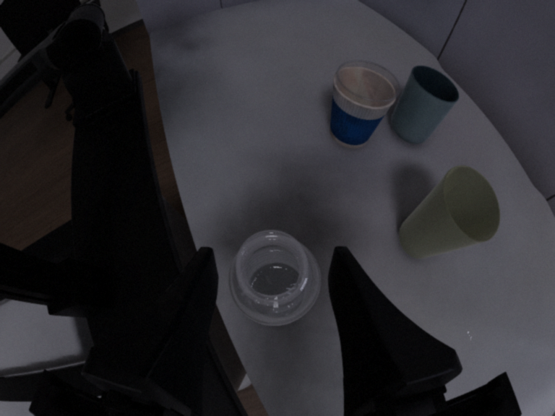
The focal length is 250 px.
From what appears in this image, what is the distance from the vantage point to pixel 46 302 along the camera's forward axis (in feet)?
0.446

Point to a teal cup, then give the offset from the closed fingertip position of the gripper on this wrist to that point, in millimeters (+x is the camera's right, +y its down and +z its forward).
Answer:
(407,118), offset (177, -145, 177)

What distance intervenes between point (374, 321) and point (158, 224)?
0.764ft

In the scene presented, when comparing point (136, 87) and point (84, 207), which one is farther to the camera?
point (136, 87)

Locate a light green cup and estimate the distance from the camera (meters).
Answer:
[446,216], 0.170 meters

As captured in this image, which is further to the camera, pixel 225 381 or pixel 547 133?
pixel 547 133

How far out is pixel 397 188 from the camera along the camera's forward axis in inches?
11.85

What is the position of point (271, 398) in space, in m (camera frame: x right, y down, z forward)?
(-0.006, 0.200, 0.209)

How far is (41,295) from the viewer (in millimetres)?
122

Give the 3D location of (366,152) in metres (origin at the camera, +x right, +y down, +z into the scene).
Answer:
(0.121, -0.077, 0.322)

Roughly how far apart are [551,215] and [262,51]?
67.3 centimetres

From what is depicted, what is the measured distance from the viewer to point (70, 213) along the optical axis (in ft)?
3.601

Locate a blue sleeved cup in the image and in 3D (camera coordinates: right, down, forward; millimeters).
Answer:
(348, 122), at (84, -101, 275)

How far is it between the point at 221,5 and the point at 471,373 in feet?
3.001

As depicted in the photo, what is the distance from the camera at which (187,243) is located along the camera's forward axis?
0.437 m

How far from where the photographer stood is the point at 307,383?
0.216 m

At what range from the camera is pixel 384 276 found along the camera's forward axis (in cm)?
25.8

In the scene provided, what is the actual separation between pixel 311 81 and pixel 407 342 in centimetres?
40.6

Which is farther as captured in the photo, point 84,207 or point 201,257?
point 84,207

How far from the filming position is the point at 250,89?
370 millimetres
